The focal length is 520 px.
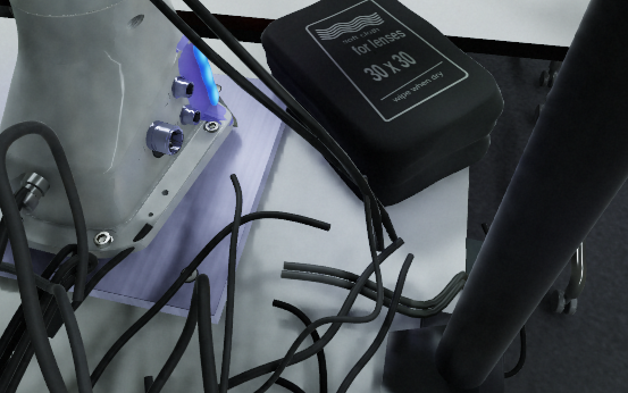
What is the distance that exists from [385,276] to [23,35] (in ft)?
1.040

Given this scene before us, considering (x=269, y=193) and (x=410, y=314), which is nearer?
(x=410, y=314)

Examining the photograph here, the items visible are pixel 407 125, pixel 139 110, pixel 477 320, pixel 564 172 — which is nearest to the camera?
pixel 564 172

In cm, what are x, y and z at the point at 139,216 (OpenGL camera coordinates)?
(-13.4, -1.5, -38.8)

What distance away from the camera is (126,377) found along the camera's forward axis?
1.161 feet

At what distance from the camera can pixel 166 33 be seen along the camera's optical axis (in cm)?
37.9

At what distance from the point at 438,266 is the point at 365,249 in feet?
0.186

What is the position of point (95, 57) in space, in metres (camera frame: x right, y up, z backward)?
(-0.150, 0.096, -0.344)

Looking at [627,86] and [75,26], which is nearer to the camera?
[627,86]

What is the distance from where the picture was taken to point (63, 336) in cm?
37.1

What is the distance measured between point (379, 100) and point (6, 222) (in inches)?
11.15

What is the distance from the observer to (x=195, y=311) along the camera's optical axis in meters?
0.295

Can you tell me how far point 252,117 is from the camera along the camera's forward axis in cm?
48.5

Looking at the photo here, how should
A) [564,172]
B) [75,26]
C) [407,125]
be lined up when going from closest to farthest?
[564,172]
[75,26]
[407,125]

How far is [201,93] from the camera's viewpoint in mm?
436

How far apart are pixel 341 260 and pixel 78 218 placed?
0.195m

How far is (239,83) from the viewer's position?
0.967 ft

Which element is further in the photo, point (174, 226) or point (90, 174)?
point (174, 226)

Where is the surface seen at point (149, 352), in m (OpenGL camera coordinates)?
(-0.117, -0.111, -0.364)

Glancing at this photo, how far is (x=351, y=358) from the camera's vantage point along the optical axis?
36.3cm

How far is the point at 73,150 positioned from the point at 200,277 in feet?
0.511

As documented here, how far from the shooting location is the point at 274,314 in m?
0.382

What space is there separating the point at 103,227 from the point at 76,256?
0.049 metres
